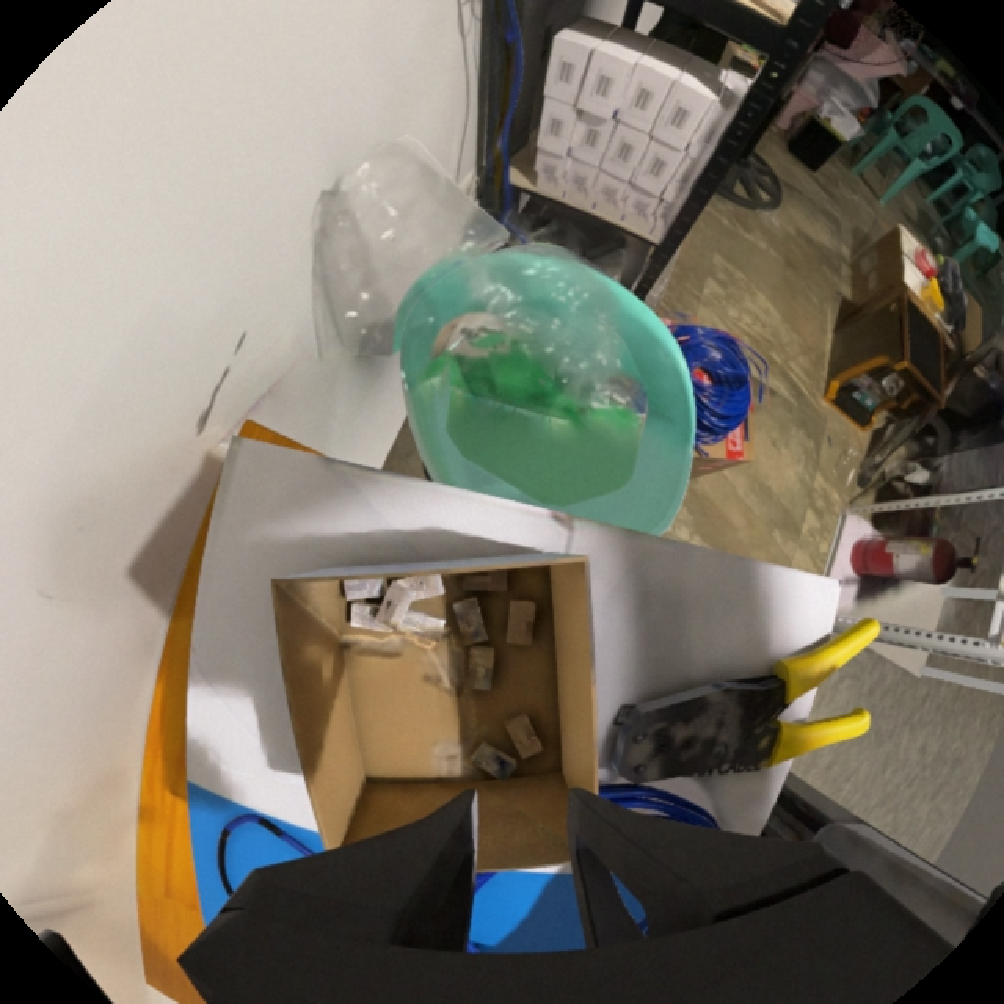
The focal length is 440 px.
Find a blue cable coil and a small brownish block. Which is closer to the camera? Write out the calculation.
Blue cable coil: pixel (738, 385), depth ≈ 85.2 cm
Small brownish block: pixel (521, 611), depth ≈ 20.9 cm
Depths: 20.9 < 85.2
Closer to the camera: small brownish block
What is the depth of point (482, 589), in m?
0.21
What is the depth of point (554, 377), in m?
0.49
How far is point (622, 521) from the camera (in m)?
0.55
